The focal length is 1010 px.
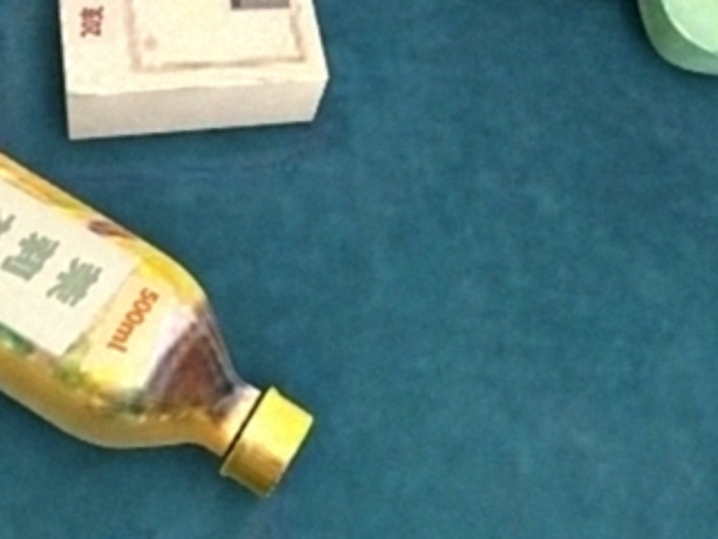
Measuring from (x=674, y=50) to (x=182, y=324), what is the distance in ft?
0.959

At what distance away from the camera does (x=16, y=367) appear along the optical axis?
0.325 meters

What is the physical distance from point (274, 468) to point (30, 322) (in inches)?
3.63

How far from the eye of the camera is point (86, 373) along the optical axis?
0.321 m

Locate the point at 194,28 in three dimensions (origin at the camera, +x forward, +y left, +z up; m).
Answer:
(0.409, 0.069, 0.100)

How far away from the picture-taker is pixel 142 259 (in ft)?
1.115

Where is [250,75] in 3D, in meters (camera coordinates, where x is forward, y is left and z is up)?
(0.406, 0.045, 0.080)

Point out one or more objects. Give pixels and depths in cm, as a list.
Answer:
- yellow tea bottle [59, 286]: 32.7 cm

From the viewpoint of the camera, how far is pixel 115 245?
1.111ft

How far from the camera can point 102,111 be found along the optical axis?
40.1 centimetres

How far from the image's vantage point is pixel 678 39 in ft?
1.587

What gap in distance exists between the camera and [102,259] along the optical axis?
13.16 inches

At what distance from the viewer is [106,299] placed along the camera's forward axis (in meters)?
0.329
